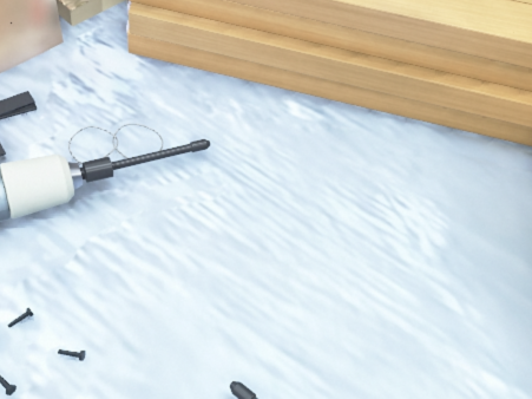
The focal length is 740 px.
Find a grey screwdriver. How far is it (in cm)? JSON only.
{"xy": [15, 195], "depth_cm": 54.9}
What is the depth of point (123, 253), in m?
0.561
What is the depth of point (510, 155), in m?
0.657
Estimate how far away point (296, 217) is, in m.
0.594
